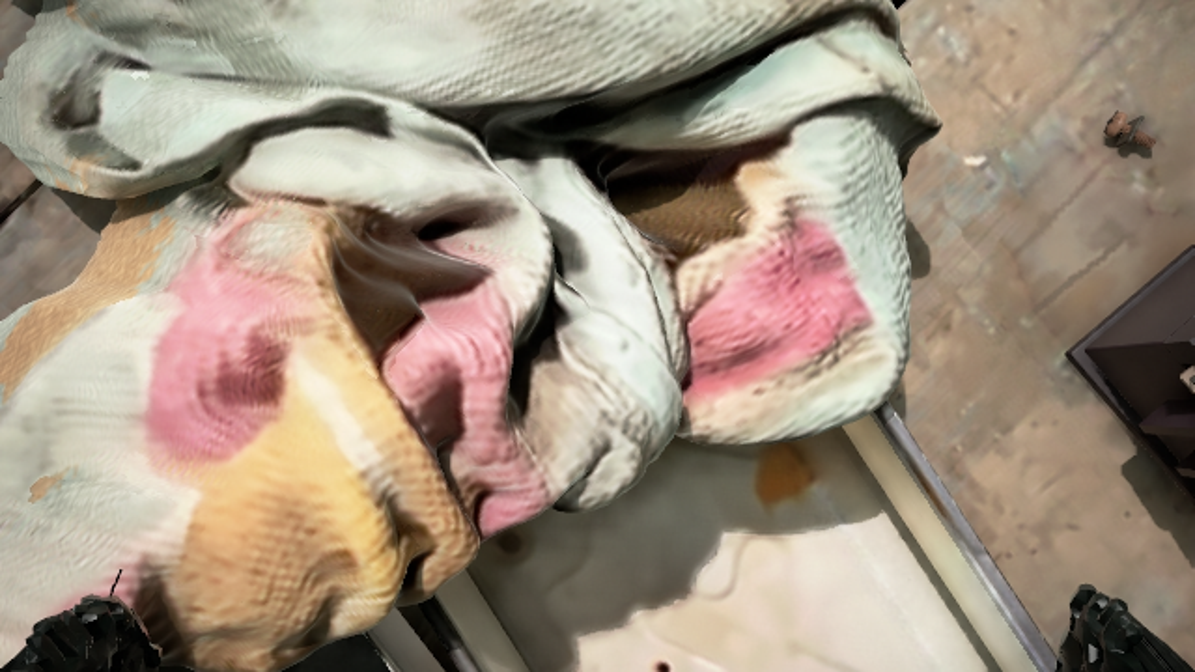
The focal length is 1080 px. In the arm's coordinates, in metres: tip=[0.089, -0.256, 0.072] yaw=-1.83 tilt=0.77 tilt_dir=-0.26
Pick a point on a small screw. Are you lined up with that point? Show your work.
Small screw: at (1117, 122)
Spot straight below the gripper: (598, 494)
Offset right in the picture ≈ 0.166 m
Offset up in the picture ≈ 0.111 m
Picture right, in the arm's axes = (cos(yaw), sin(yaw)) = (cos(-1.83), sin(-1.83)) = (-0.256, -0.967)
Picture up, in the arm's axes = (-sin(yaw), cos(yaw)) = (0.967, -0.256)
Move = offset right × picture right + offset up × picture up = 0.166 × (-0.256, -0.967) + 0.111 × (0.967, -0.256) = (0.065, -0.189) m
Goal = tip + move = (0.089, -0.256) + (0.065, -0.189) = (0.154, -0.445) m
Length of the move = √(0.065² + (-0.189)²) = 0.200 m
Lined up (within 0.02 m)? 0.200 ≥ 0.02, so no
